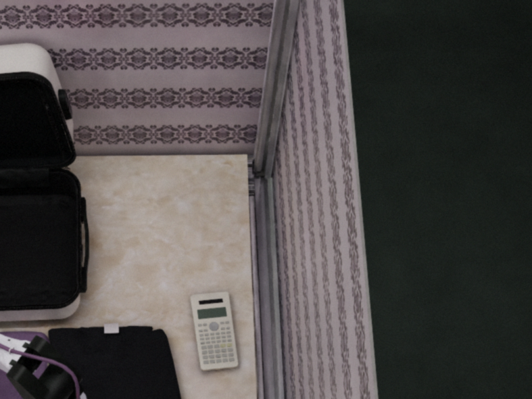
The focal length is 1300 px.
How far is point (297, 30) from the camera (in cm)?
240.6
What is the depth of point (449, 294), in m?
3.58
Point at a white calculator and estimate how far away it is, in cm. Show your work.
Pixel: (210, 333)
Edges: (195, 334), (233, 328)
Span in the image = √((233 − 195)² + (334 − 328)²) = 38 px
Actual span ≈ 8.0 cm
Depth = focal length × actual span ÷ span in the image = 1300 × 8.0 ÷ 38 = 273.7 cm
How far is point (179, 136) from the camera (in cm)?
282.8
